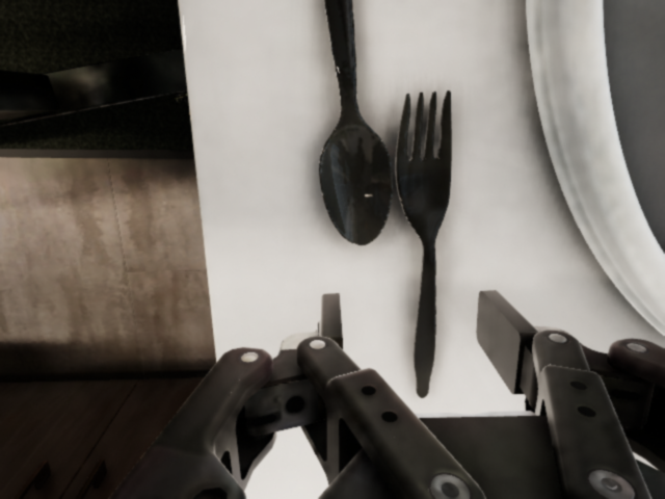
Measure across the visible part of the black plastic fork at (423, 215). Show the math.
True size ≈ 14.4 cm
Endpoints: (423, 95), (423, 398)
Apparent size = 398 − 95 = 303 px
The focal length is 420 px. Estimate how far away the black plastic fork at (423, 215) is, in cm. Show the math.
Distance from the camera = focal length × true size / apparent size = 420 × 14.4 / 303 = 20.0 cm
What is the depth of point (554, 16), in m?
0.146
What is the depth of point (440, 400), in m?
0.221
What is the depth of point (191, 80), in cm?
16.9
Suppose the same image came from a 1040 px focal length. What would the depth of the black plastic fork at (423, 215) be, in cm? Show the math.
Distance from the camera = focal length × true size / apparent size = 1040 × 14.4 / 303 = 49.4 cm
